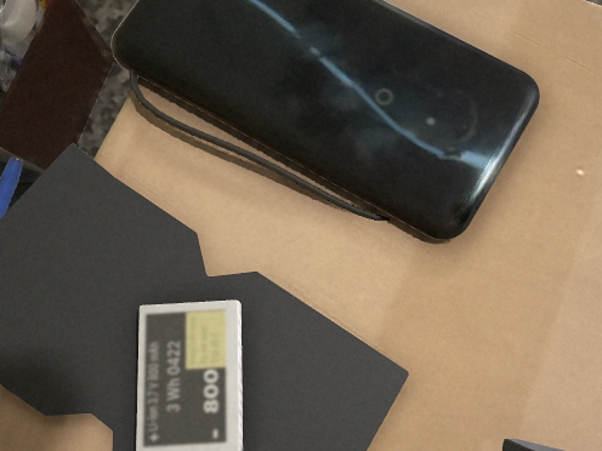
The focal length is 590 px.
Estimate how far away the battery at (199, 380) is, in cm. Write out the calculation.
Physical size ≈ 3.4 cm
Opposite edges: (137, 380), (241, 380)
Size in pixels = 241 - 137 = 104 px
Depth = focal length × physical size / size in pixels = 590 × 3.4 / 104 = 19.3 cm
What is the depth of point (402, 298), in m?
0.20
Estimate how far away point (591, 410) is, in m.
0.20
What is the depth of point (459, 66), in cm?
21.2
